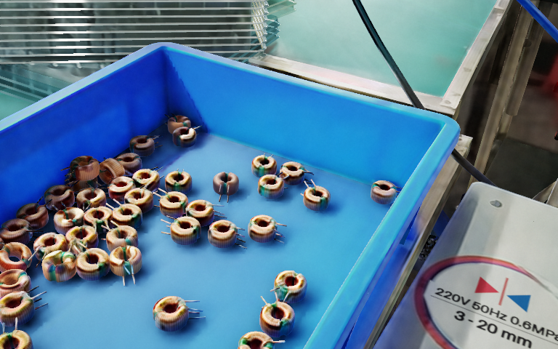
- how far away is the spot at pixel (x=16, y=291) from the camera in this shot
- 376 mm.
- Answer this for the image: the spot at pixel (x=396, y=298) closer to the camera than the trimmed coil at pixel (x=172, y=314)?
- No.
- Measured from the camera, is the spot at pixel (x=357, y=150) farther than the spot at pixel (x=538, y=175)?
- No.
